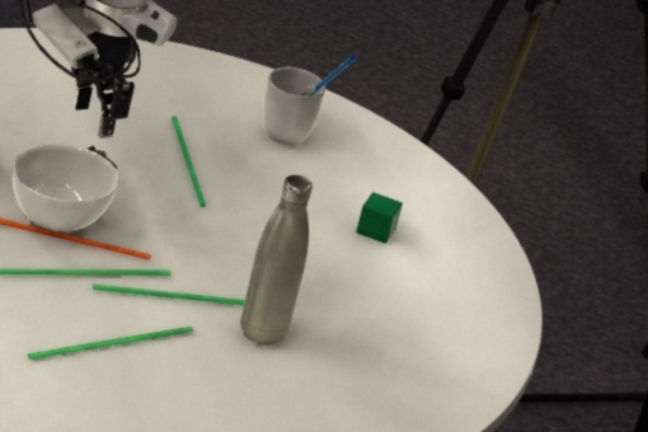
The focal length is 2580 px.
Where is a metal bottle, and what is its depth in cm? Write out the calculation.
Position in the image: (264, 328)
Edge pixels: (252, 265), (302, 278)
Apparent size = √((302 − 252)² + (278 − 265)²) = 52 px
Physical size ≈ 6.9 cm
Depth = focal length × physical size / apparent size = 2580 × 6.9 / 52 = 342.3 cm
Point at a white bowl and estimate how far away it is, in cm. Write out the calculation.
Position in the image: (76, 191)
Edge pixels: (14, 189), (116, 189)
Apparent size = 116 − 14 = 102 px
Physical size ≈ 14.5 cm
Depth = focal length × physical size / apparent size = 2580 × 14.5 / 102 = 366.8 cm
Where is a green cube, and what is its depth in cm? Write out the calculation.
Position in the image: (380, 217)
Edge pixels: (372, 238), (386, 196)
Apparent size = √((386 − 372)² + (238 − 196)²) = 44 px
Physical size ≈ 6.7 cm
Depth = focal length × physical size / apparent size = 2580 × 6.7 / 44 = 392.9 cm
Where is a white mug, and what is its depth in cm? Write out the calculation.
Position in the image: (292, 127)
Edge pixels: (283, 143), (299, 68)
Apparent size = √((299 − 283)² + (143 − 68)²) = 77 px
Physical size ≈ 12.3 cm
Depth = focal length × physical size / apparent size = 2580 × 12.3 / 77 = 412.1 cm
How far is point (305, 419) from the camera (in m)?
3.438
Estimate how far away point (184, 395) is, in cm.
343.1
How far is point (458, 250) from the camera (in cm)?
387.2
